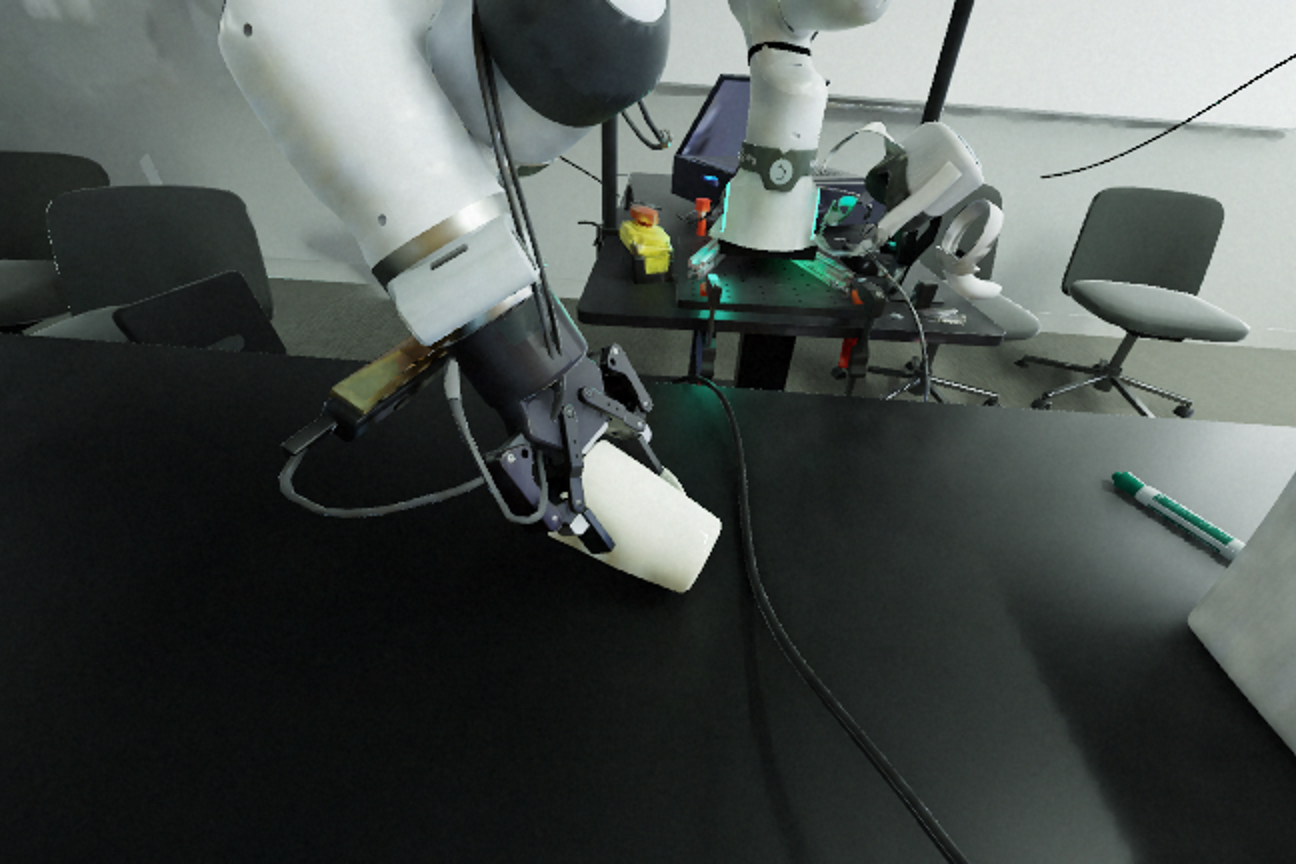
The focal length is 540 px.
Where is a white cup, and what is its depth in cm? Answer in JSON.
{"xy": [681, 533], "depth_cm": 37.0}
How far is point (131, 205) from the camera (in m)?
1.450
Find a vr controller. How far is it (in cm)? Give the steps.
Position in the image: (963, 269)
Edge pixels: (969, 204), (969, 298)
Apparent size = 298 − 204 = 94 px
Physical size ≈ 13.7 cm
Depth = focal length × physical size / apparent size = 540 × 13.7 / 94 = 78.7 cm
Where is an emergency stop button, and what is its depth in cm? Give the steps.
Position in the image: (645, 243)
Edge pixels: (647, 206), (647, 283)
Apparent size = 283 − 206 = 77 px
Physical size ≈ 11.7 cm
Depth = focal length × physical size / apparent size = 540 × 11.7 / 77 = 82.1 cm
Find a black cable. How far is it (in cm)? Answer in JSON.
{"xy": [805, 671], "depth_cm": 32.6}
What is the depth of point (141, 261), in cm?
149.4
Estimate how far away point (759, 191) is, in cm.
81.2
